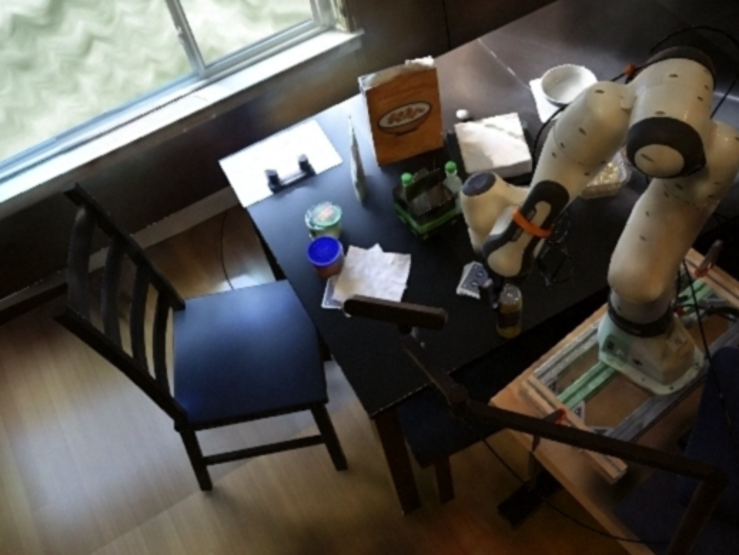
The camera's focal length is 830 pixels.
Tell me how far into the scene the white rectangular board located at column 283, row 157 sits, measured from the camera. Use cm. Tell me briefly. About 235 cm from the camera.
Tell me how far into the scene the chair located at column 247, row 335 sits, measured from the camera. Use cm. Tell me briefly. About 235 cm from the camera.
Tell me how far into the scene the carton located at column 398, row 120 sits, measured from the camera. Use cm. Tell me briefly. About 217 cm from the camera.
